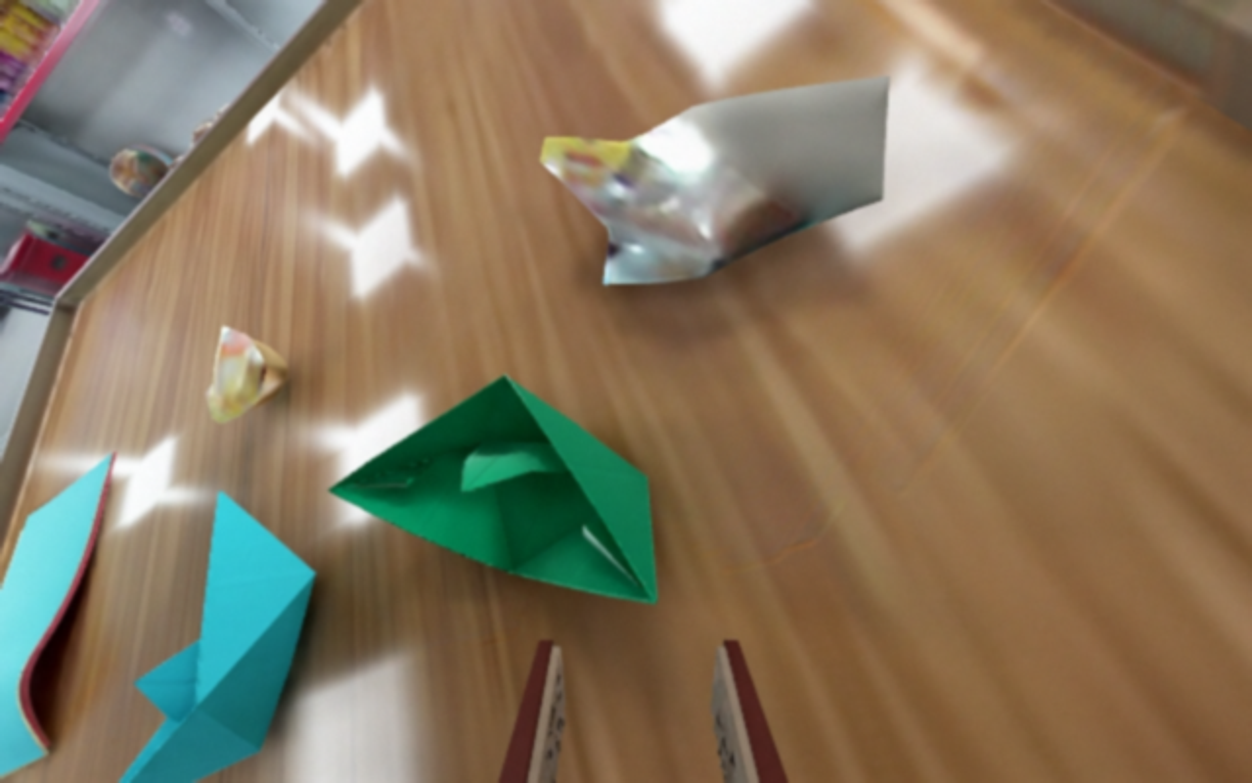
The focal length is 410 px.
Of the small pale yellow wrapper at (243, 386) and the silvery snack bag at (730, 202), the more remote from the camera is the small pale yellow wrapper.
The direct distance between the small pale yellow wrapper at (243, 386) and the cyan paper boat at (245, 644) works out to 7.9 inches.
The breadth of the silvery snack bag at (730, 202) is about 2.6 inches.
